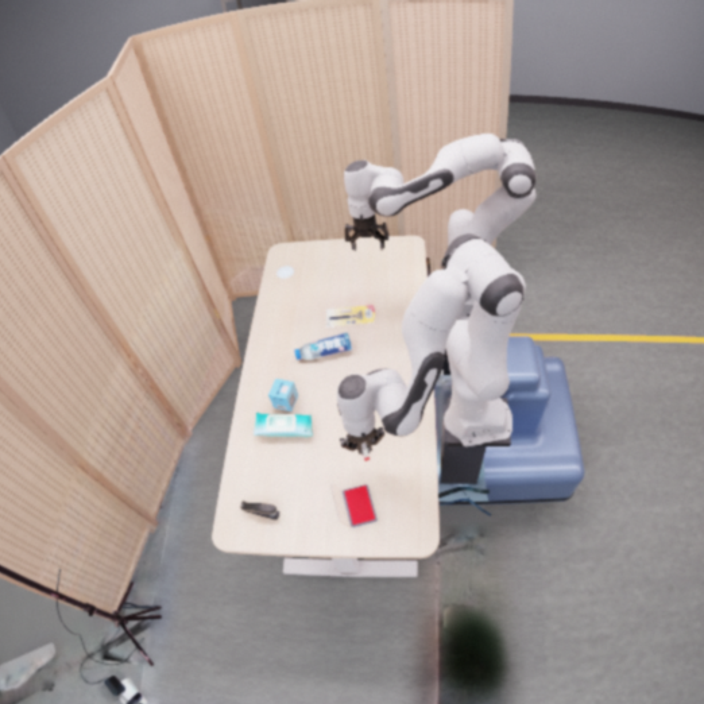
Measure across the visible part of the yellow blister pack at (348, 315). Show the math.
Real size ≈ 18.6 cm
Edges: (326, 318), (374, 313)
Size in pixels = √((374 - 326)² + (318 - 313)²) = 48 px
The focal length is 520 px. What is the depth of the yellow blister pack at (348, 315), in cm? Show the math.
Distance = focal length · real size / size in pixels = 520 · 18.6 / 48 = 201.5 cm
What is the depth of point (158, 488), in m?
2.352
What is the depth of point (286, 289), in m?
2.094
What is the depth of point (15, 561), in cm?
146.9
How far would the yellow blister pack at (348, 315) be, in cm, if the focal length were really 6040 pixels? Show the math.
Distance = focal length · real size / size in pixels = 6040 · 18.6 / 48 = 2340.5 cm
